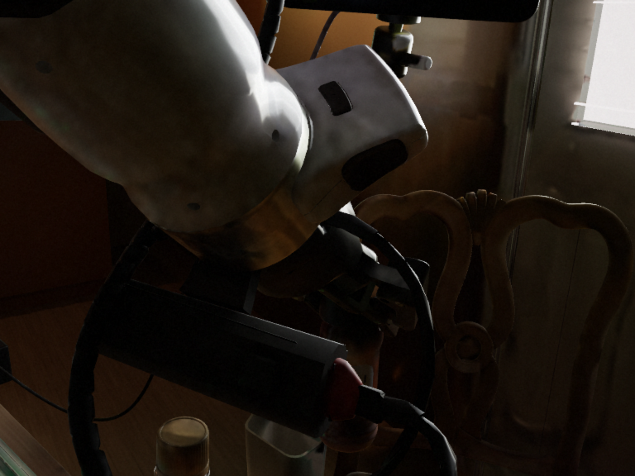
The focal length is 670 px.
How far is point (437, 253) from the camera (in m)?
1.725
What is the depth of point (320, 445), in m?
1.430
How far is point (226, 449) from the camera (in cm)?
191.8
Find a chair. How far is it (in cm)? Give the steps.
Position in the image: (467, 341)
Endpoints: (457, 455), (499, 198)
Size in the image = sqrt((499 - 457)^2 + (455 - 198)^2) = 260 px
Actual size ≈ 45.4 cm
Depth = focal length * actual size / size in the image = 670 * 45.4 / 260 = 117.0 cm
